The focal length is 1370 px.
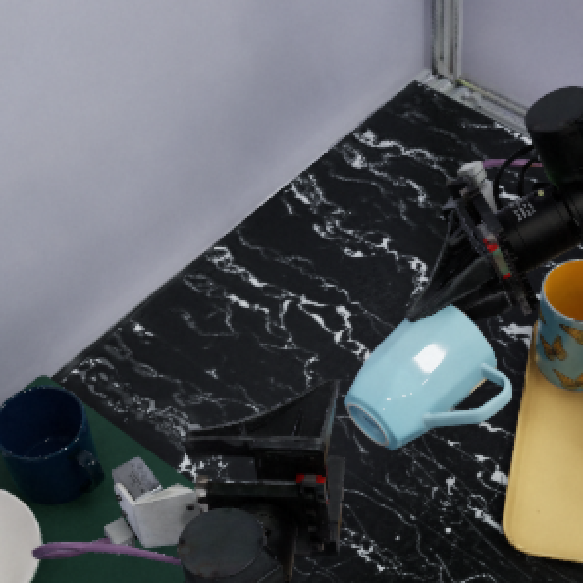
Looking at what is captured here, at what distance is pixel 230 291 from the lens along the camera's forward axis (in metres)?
1.531

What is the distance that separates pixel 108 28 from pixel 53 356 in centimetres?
37.6

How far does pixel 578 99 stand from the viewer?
3.560 ft

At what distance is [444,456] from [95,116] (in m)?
0.487

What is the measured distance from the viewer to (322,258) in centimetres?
155.5

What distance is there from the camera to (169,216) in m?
1.561

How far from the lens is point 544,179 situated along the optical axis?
1613 mm

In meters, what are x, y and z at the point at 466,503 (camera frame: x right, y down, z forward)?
(0.170, 0.206, 1.320)

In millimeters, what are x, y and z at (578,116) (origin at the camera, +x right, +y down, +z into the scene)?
(223, -136, 1067)

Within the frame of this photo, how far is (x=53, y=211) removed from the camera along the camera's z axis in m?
1.403

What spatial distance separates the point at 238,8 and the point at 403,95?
0.322 m

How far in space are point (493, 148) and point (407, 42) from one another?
0.221 meters

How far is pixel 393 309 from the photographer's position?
1495 mm

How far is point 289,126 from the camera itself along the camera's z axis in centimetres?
166.6
